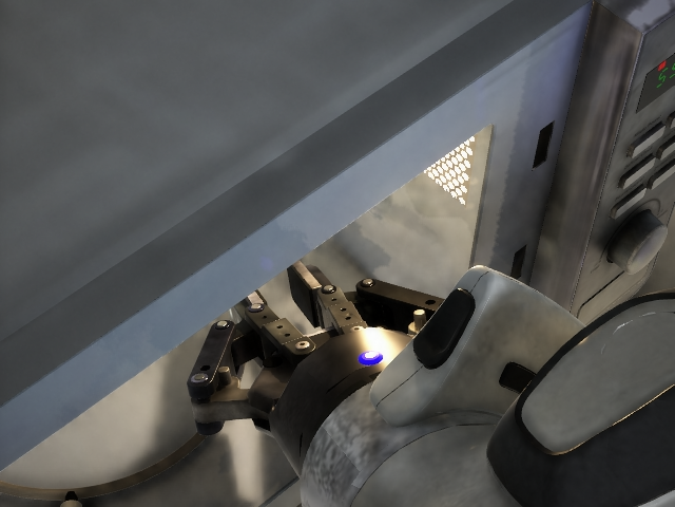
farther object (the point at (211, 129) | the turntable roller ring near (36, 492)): the turntable roller ring near (36, 492)
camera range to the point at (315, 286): 70.4 cm
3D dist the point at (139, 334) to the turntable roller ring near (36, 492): 20.9 cm
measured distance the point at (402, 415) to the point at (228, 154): 11.4 cm
